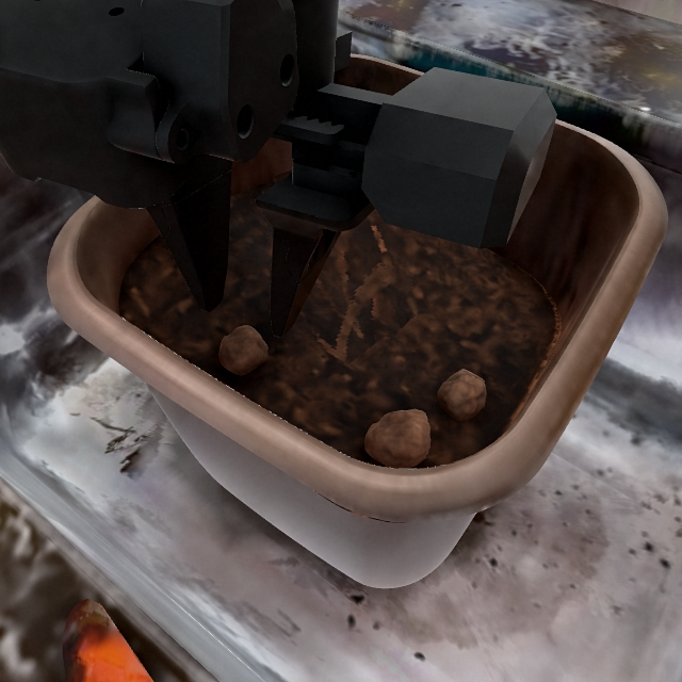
<question>How far does the camera sit from pixel (309, 255) in meters? Tell me briefly.</question>
<answer>In this image, the depth of pixel (309, 255) is roughly 0.198 meters.</answer>
<question>Say the depth of the soil clod at (234, 358). [meters] Tell me briefly.</question>
<answer>From the lens, the soil clod at (234, 358) is about 0.250 meters away.</answer>
<question>If you measured straight from pixel (494, 234) to the soil clod at (234, 358) with a ruler, what would you get in meters? Tell me briefly.</question>
<answer>The real-world distance between pixel (494, 234) and the soil clod at (234, 358) is approximately 0.131 meters.</answer>
<question>So how far away from us is pixel (12, 509) in this picture in meters? Tell me briefly.</question>
<answer>From the viewpoint of this photo, pixel (12, 509) is 0.181 meters away.</answer>
<question>how far away is pixel (398, 208) from the camera in this shot
[meters] Tell me briefly.</question>
<answer>Looking through the camera, pixel (398, 208) is about 0.157 meters away.</answer>
<question>I'd like to know the distance between pixel (523, 262) and pixel (309, 255). [meters] Tell me briefly.</question>
<answer>Pixel (309, 255) lies at a distance from pixel (523, 262) of about 0.164 meters.</answer>
<question>Depth estimate for pixel (243, 510), please. [meters] Tell me briefly.</question>
<answer>From where the picture was taken, pixel (243, 510) is about 0.378 meters away.</answer>
<question>What is the depth value of pixel (398, 533) in meters? Tell me briefly.</question>
<answer>Measured from the camera, pixel (398, 533) is 0.227 meters away.</answer>
